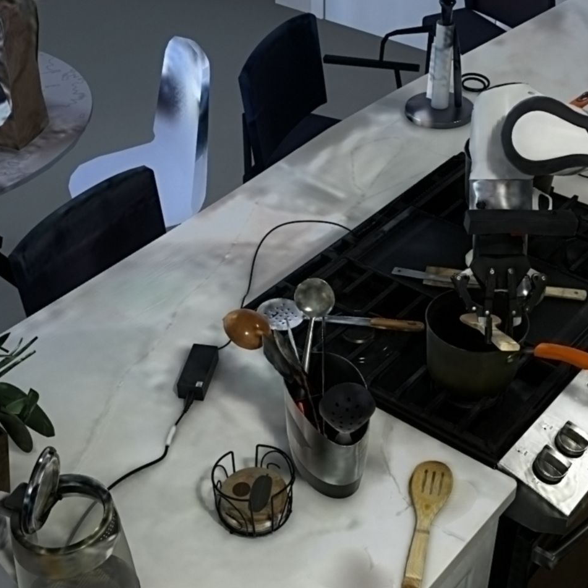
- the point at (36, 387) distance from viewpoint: 1.79 meters
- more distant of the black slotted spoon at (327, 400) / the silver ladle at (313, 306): the silver ladle
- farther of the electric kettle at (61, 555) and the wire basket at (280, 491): the wire basket
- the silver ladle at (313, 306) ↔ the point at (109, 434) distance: 0.40 meters
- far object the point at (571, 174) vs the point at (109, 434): the point at (109, 434)
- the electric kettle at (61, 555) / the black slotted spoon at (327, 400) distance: 0.37 meters
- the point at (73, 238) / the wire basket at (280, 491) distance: 0.94 meters
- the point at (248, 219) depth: 2.19 meters
